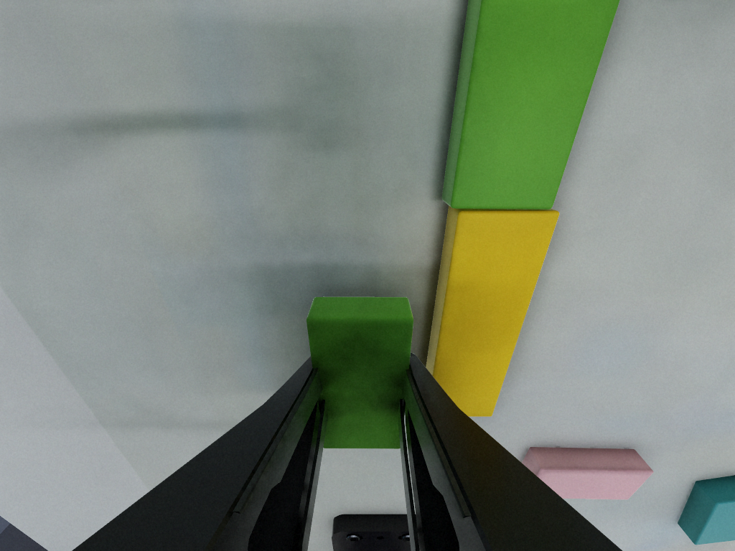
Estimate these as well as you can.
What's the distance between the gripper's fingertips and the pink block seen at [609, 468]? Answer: 16.0 cm
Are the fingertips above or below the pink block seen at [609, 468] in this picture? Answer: above
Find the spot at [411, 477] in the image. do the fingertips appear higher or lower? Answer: higher
